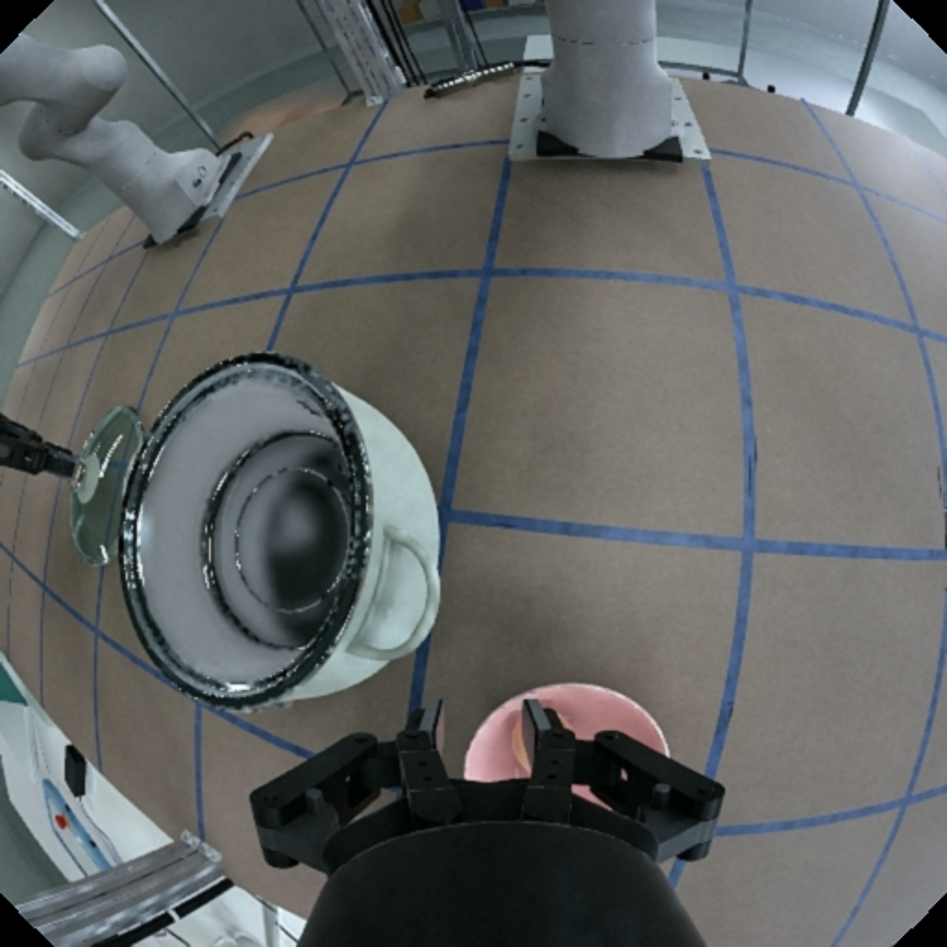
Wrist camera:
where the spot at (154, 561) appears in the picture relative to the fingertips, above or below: Above
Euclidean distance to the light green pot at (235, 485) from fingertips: 11.6 inches
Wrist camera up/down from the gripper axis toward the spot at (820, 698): Down
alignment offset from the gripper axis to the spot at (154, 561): 10.2 inches to the left, 2.2 inches up
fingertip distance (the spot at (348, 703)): 8.0 inches
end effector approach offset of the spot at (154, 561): 3.9 inches
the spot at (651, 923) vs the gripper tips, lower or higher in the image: Lower
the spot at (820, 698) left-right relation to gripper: Right
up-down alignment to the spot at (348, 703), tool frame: 2.5 inches down
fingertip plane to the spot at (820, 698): 2.8 inches
